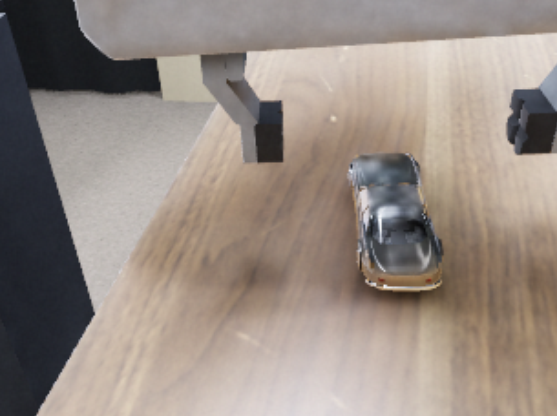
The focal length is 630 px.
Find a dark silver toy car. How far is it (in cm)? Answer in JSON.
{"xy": [406, 221], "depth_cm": 21.9}
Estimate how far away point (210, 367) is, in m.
0.197
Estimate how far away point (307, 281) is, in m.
0.223
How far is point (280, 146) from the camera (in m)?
0.221
